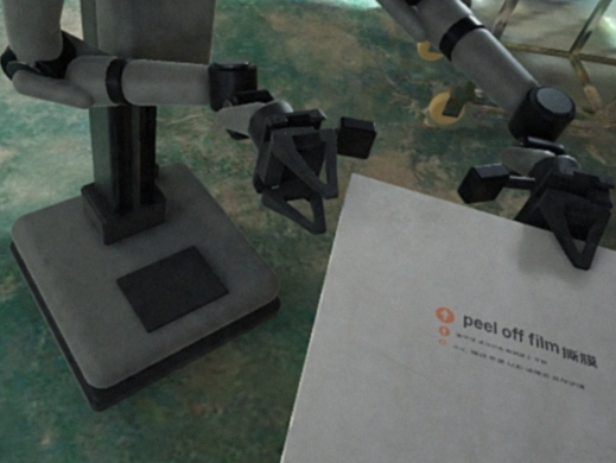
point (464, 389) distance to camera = 0.488 meters
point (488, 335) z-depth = 0.528 meters
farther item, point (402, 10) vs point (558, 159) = point (402, 10)
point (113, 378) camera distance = 1.143 meters
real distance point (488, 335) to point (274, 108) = 0.312 meters
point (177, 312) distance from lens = 1.222 meters
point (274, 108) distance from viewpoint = 0.633 meters
